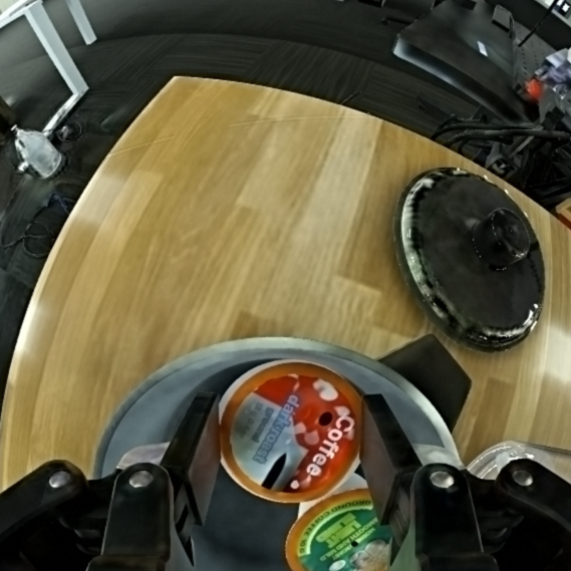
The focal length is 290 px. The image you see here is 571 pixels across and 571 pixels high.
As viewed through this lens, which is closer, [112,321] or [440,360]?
[440,360]

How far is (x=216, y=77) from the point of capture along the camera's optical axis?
120.7 cm

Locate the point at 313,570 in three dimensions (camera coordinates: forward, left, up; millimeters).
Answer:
(70, -10, -104)

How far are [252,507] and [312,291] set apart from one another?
115 millimetres

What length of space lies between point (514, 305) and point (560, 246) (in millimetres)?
109

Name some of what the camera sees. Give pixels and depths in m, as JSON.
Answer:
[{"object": "coffee pod", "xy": [282, 442], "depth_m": 0.083}, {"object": "black pot lid", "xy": [488, 286], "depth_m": 0.132}]

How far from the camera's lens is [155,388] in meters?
0.080

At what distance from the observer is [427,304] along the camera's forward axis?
13.7cm

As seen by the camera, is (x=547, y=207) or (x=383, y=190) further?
(x=547, y=207)

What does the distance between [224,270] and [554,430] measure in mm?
247

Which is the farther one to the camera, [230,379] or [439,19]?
[439,19]

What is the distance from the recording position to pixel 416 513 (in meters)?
0.036

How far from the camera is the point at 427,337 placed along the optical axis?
84 mm

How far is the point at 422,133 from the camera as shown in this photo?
1.125 m

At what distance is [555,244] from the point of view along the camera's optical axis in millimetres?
161

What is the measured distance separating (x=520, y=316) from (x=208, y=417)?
16.9cm

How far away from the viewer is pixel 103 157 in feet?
3.500

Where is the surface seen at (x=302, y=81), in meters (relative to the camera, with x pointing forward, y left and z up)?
(1.198, -0.081, 1.011)
